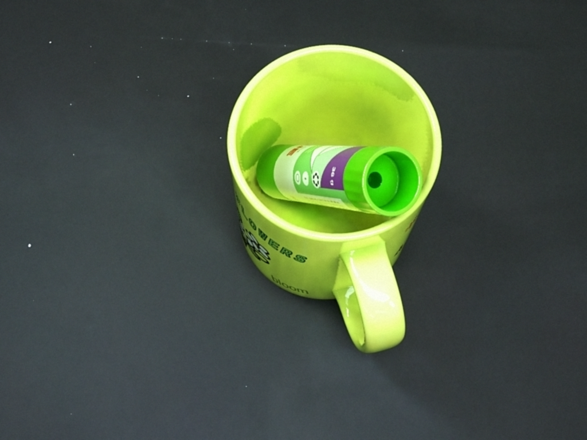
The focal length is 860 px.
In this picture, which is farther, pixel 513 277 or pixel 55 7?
pixel 55 7

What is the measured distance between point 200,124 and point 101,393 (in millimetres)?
145

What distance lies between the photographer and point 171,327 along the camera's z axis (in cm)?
41.3

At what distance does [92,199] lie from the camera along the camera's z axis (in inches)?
17.11

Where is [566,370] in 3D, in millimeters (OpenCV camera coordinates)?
(129, 71, 409)

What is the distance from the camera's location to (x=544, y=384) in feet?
1.33

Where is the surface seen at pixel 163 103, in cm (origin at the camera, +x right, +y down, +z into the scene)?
(-6.8, -6.1, 45.3)

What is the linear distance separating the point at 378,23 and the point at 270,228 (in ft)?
0.59

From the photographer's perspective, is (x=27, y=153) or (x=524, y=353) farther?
(x=27, y=153)

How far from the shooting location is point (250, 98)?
13.88 inches

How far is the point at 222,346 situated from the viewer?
0.41 m

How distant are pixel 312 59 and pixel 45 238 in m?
0.17

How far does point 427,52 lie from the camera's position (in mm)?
466

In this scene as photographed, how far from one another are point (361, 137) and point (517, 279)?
0.10 m

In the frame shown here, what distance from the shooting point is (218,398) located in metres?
0.40

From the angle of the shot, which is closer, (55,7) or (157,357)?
(157,357)

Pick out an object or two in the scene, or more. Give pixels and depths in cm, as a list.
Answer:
- green glue stick (372, 169): 33.8 cm

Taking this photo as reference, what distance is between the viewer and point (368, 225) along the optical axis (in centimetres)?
42.4
